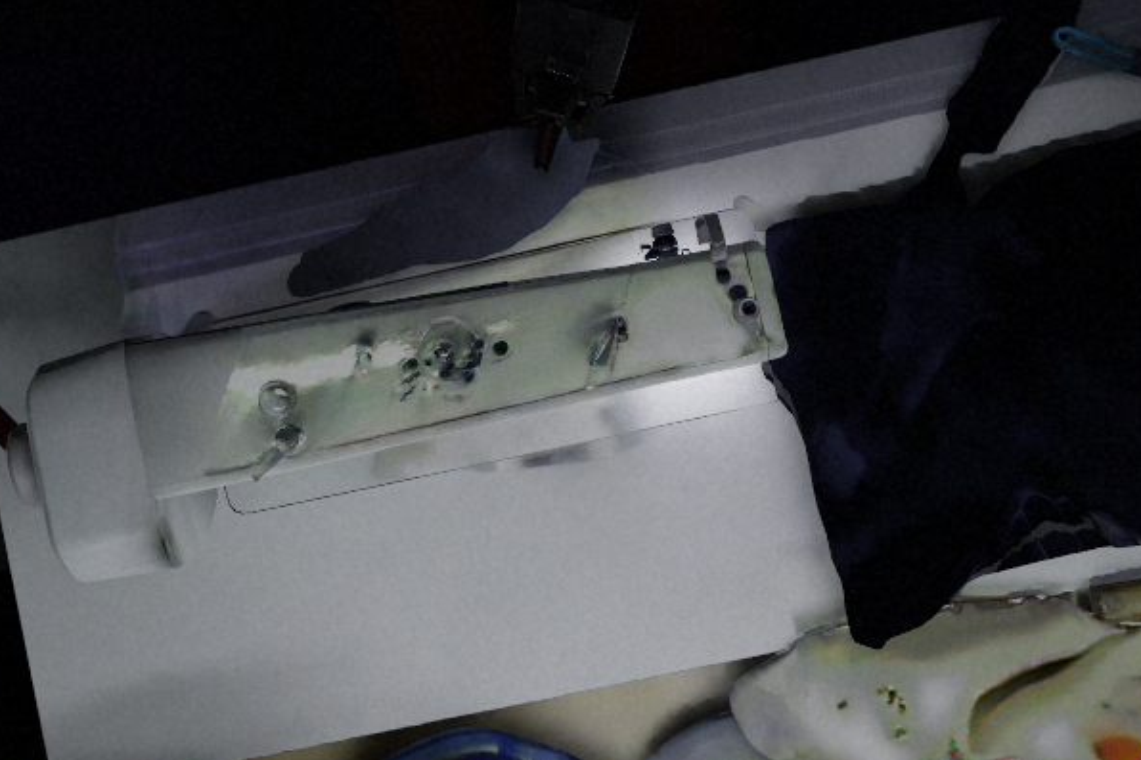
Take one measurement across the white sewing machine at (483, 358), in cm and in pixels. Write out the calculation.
True size: about 59.8 cm
Endpoints: (38, 482), (771, 279)
Size in the image = sqrt((771 - 38)^2 + (482 - 279)^2) = 761 px
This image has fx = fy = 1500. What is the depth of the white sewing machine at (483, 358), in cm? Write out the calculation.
Distance from the camera = focal length * true size / size in the image = 1500 * 59.8 / 761 = 117.9 cm
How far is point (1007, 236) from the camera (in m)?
1.334
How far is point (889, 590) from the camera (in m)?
1.321
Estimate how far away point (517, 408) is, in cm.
117.2
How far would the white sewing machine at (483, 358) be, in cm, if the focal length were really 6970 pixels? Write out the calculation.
Distance from the camera = focal length * true size / size in the image = 6970 * 59.8 / 761 = 547.7 cm
